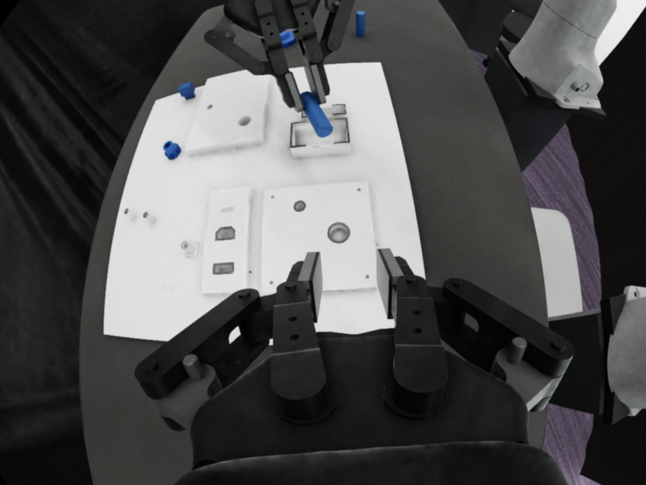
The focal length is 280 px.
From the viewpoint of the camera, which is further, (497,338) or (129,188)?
(129,188)

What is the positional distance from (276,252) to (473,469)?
257mm

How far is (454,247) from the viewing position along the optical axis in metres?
0.269

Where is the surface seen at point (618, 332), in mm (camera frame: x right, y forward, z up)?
(358, 187, -107)

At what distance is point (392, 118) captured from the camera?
1.054 ft

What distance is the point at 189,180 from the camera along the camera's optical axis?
0.319 m

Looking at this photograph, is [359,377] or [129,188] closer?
[359,377]

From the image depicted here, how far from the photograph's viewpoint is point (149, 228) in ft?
0.997

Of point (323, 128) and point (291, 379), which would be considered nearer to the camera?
point (291, 379)

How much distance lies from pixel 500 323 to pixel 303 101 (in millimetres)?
229

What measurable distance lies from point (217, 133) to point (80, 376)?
0.388 m

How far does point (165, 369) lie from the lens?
0.217 feet

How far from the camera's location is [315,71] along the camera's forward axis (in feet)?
0.675

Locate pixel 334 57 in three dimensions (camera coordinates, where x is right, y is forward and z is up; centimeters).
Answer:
(1.5, 38.2, 29.7)

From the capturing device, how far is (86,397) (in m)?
0.245

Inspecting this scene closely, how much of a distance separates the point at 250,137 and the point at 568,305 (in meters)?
1.059

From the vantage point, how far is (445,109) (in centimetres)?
33.0

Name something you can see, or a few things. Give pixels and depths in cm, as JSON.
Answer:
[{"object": "thin blue rod", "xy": [315, 111], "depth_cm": 22.0}]
